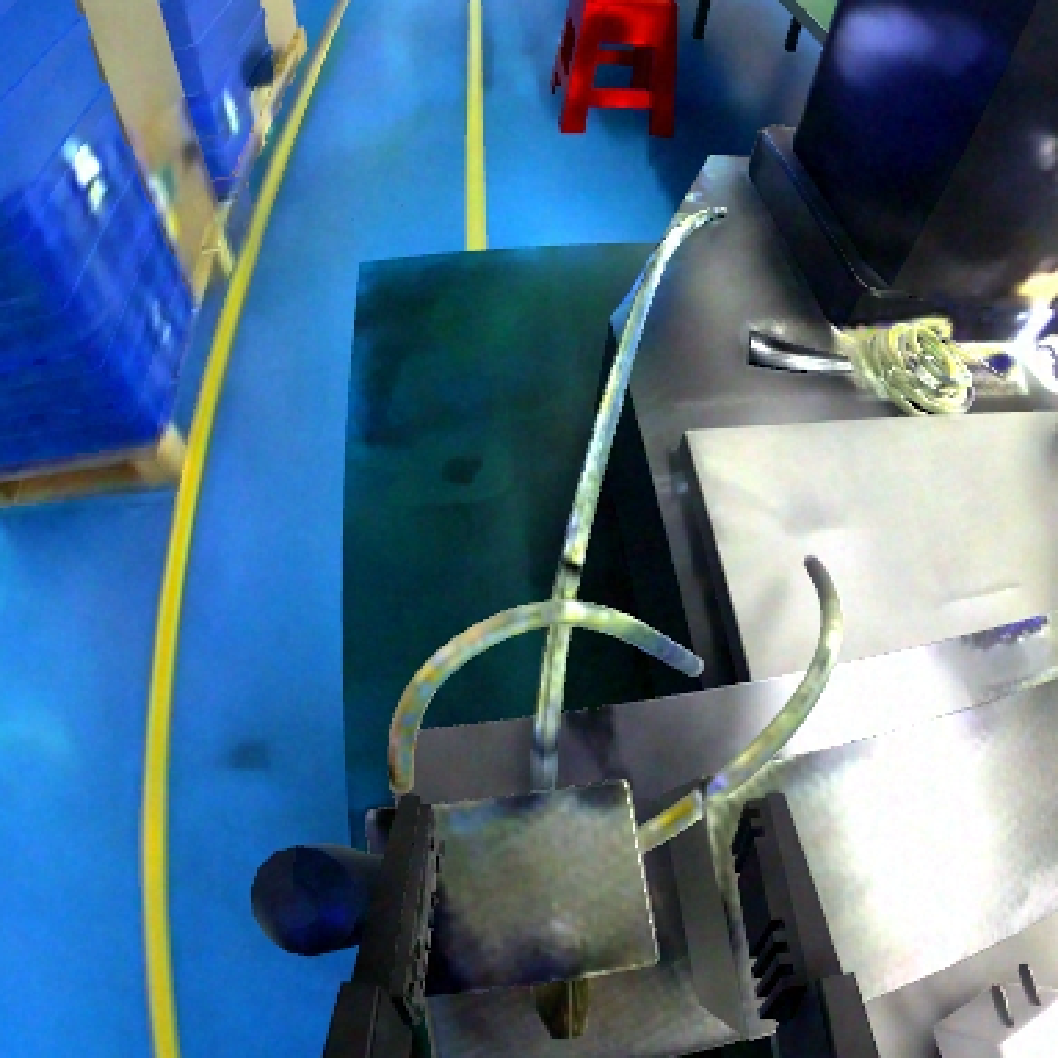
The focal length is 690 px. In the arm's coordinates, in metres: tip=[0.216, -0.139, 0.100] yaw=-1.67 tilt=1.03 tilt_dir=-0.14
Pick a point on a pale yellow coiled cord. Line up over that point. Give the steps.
Pale yellow coiled cord: pixel (882, 343)
Spot straight below the gripper: (572, 834)
Error right in the picture ≈ 0.160 m
Error up in the picture ≈ 0.215 m
Picture right, in the arm's axes = (cos(yaw), sin(yaw)) = (cos(-1.67), sin(-1.67)) = (-0.099, -0.995)
Picture up, in the arm's axes = (-sin(yaw), cos(yaw)) = (0.995, -0.099)
Move = error right * picture right + error up * picture up = 0.160 * (-0.099, -0.995) + 0.215 * (0.995, -0.099) = (0.198, -0.180) m
New position = tip + move = (0.216, -0.139) + (0.198, -0.180) = (0.414, -0.319) m
Distance to move = sqrt(0.198^2 + (-0.180)^2) = 0.268 m
Lined up already (within 0.02 m)? 0.268 >= 0.02, so no
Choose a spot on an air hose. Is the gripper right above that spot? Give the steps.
Air hose: pixel (650, 280)
Spot straight below the gripper: (572, 834)
Error right in the picture ≈ 0.033 m
Error up in the picture ≈ 0.200 m
Picture right, in the arm's axes = (cos(yaw), sin(yaw)) = (cos(-1.67), sin(-1.67)) = (-0.099, -0.995)
Picture up, in the arm's axes = (-sin(yaw), cos(yaw)) = (0.995, -0.099)
Move = error right * picture right + error up * picture up = 0.033 * (-0.099, -0.995) + 0.200 * (0.995, -0.099) = (0.196, -0.053) m
New position = tip + move = (0.216, -0.139) + (0.196, -0.053) = (0.412, -0.192) m
Distance to move = sqrt(0.196^2 + (-0.053)^2) = 0.203 m
Lined up (within 0.02 m)? 0.203 >= 0.02, so no
